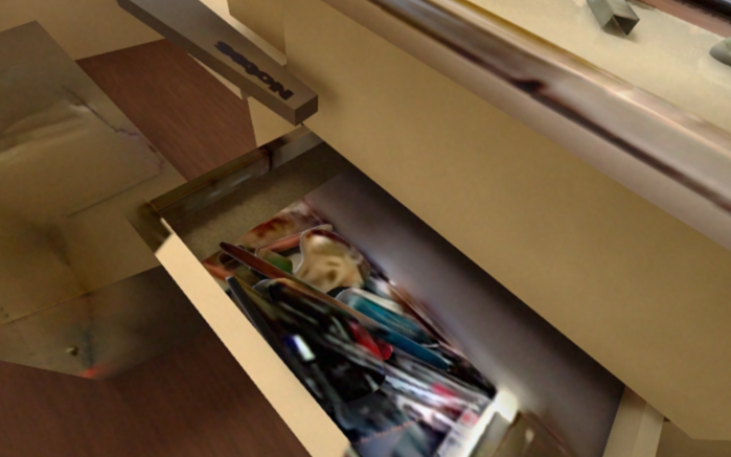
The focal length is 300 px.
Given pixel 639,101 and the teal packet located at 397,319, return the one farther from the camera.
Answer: teal packet located at 397,319
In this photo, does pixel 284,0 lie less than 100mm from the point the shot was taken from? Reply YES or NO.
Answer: NO.
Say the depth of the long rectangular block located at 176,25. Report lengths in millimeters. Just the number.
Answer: 235
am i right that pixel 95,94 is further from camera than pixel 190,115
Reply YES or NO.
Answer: NO.
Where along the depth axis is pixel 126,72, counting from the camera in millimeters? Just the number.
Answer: 1195
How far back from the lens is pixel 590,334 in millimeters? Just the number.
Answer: 186
